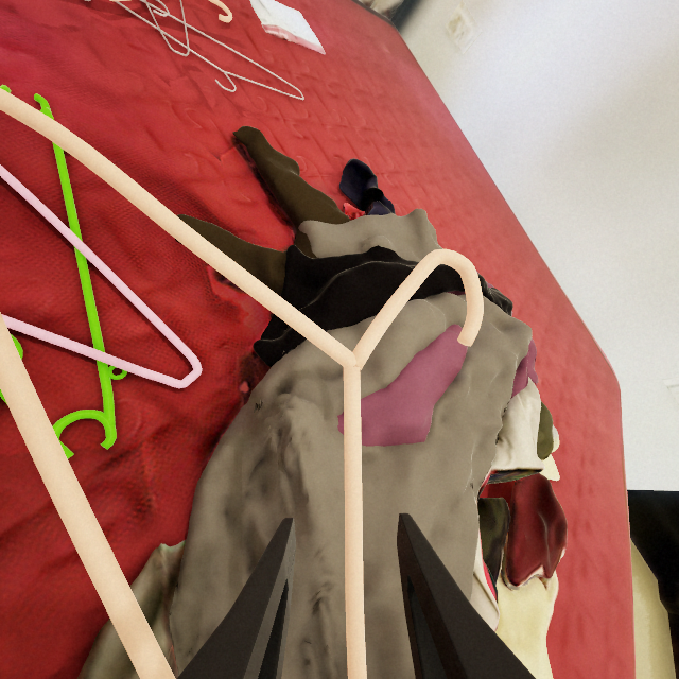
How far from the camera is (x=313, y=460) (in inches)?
9.87

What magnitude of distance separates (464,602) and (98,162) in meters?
0.201

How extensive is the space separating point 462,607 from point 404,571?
29 millimetres

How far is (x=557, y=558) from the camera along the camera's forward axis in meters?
0.505

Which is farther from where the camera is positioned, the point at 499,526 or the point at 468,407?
the point at 499,526

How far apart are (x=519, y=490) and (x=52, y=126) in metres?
0.668

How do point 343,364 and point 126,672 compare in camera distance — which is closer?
point 343,364

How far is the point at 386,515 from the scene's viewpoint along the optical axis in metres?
0.270

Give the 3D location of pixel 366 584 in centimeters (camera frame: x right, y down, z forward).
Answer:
(2.3, 20.5, 24.6)

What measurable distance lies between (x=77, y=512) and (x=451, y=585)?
137 millimetres

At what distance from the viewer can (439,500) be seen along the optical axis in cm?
29.3

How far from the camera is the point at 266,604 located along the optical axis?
0.205 feet

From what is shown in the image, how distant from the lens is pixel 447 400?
1.114 ft

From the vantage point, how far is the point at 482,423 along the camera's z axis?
1.124 ft

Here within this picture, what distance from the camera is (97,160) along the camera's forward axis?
0.131m

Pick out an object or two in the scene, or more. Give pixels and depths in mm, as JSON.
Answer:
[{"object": "grey garment", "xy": [393, 415], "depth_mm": 293}, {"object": "green plastic hanger", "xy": [108, 421], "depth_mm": 263}, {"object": "white packet", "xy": [271, 19], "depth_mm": 714}, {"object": "peach hanger", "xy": [357, 535], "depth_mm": 137}, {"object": "navy garment", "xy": [363, 179], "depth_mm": 648}, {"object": "pink plastic hanger", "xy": [117, 361], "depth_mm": 276}]

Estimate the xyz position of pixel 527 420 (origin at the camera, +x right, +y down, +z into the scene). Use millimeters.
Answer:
(268, 116, 417)

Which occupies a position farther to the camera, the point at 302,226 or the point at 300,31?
the point at 300,31
